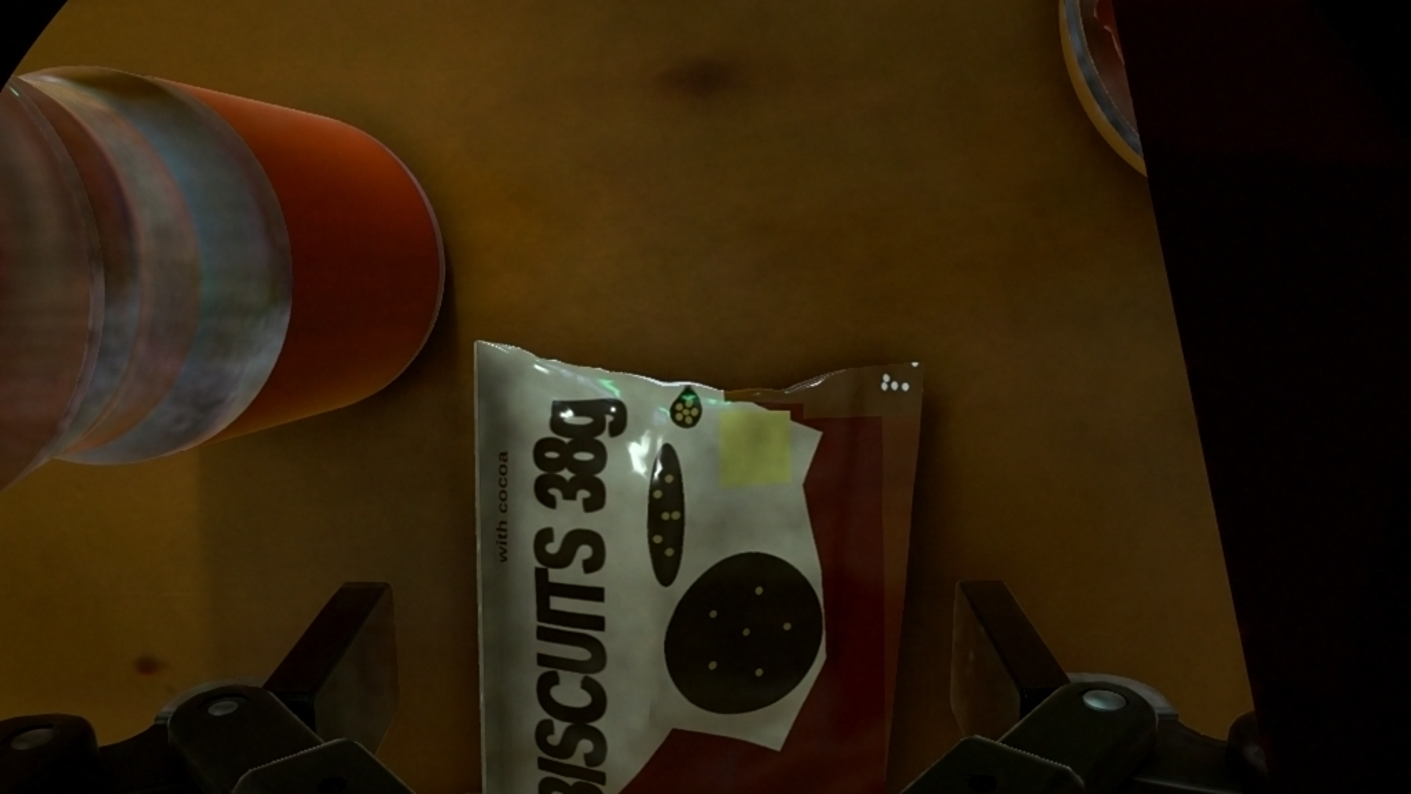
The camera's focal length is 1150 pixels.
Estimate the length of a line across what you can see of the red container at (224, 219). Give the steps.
Physical span ≈ 4.8 cm
Opposite edges: (221, 440), (226, 93)
Span in pixels = √((226 - 221)² + (440 - 93)²) = 347 px
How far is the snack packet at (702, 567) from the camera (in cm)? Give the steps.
Physical span ≈ 7.0 cm
Opposite edges: (476, 567), (906, 567)
Span in pixels = 906 - 476 = 430 px
Depth = focal length · physical span / span in pixels = 1150 · 7.0 / 430 = 18.7 cm
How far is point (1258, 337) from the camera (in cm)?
1.9
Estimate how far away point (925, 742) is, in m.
0.206
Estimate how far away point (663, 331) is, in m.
0.205
